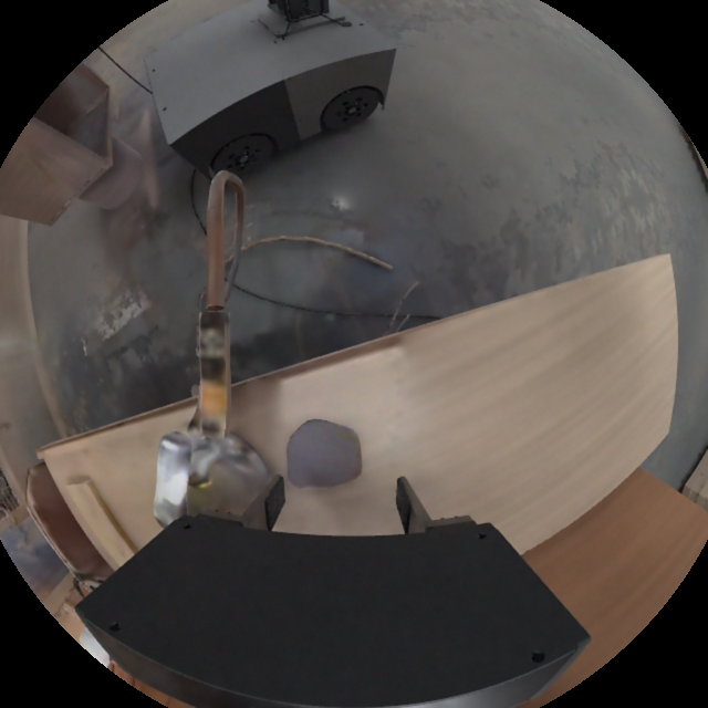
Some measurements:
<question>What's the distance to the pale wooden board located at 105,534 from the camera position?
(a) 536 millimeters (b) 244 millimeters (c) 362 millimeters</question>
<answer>b</answer>
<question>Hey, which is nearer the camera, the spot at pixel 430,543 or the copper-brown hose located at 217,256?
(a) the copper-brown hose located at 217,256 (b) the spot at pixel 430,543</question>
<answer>b</answer>
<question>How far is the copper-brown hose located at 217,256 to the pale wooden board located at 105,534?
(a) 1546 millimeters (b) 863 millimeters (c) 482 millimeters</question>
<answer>c</answer>
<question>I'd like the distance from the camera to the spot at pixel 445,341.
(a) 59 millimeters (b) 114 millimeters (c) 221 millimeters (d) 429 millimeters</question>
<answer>c</answer>
